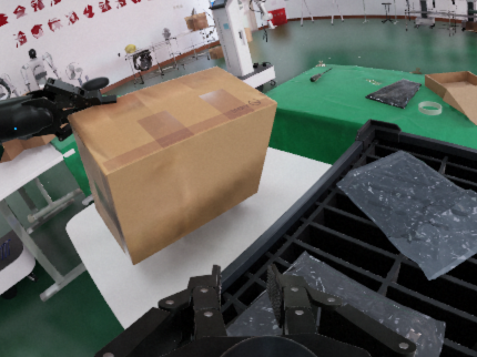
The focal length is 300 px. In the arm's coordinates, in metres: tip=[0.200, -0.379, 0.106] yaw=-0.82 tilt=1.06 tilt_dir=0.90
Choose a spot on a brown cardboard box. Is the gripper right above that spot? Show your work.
Brown cardboard box: at (151, 177)
Going straight down, the gripper lands at: (268, 341)
Error right in the picture ~ -0.126 m
Error up in the picture ~ 0.211 m
Picture right, in the arm's axes = (cos(yaw), sin(yaw)) = (cos(-0.82), sin(-0.82)) = (0.682, -0.731)
Picture up, in the arm's axes = (-sin(yaw), cos(yaw)) = (0.731, 0.682)
Move = error right * picture right + error up * picture up = -0.126 * (0.682, -0.731) + 0.211 * (0.731, 0.682) = (0.068, 0.236) m
Target = tip + move = (0.200, -0.379) + (0.068, 0.236) = (0.268, -0.143) m
Length of the move = sqrt(0.068**2 + 0.236**2) = 0.246 m
Lined up (within 0.02 m)? 0.246 >= 0.02, so no
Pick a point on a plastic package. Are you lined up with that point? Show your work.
Plastic package: at (438, 247)
Going straight down, the gripper lands at: (268, 341)
Error right in the picture ~ 0.204 m
Error up in the picture ~ 0.057 m
Picture right, in the arm's axes = (cos(yaw), sin(yaw)) = (cos(-0.82), sin(-0.82)) = (0.682, -0.731)
Picture up, in the arm's axes = (-sin(yaw), cos(yaw)) = (0.731, 0.682)
Move = error right * picture right + error up * picture up = 0.204 * (0.682, -0.731) + 0.057 * (0.731, 0.682) = (0.181, -0.110) m
Target = tip + move = (0.200, -0.379) + (0.181, -0.110) = (0.381, -0.489) m
Length of the move = sqrt(0.181**2 + (-0.110)**2) = 0.212 m
Lined up (within 0.02 m)? 0.212 >= 0.02, so no
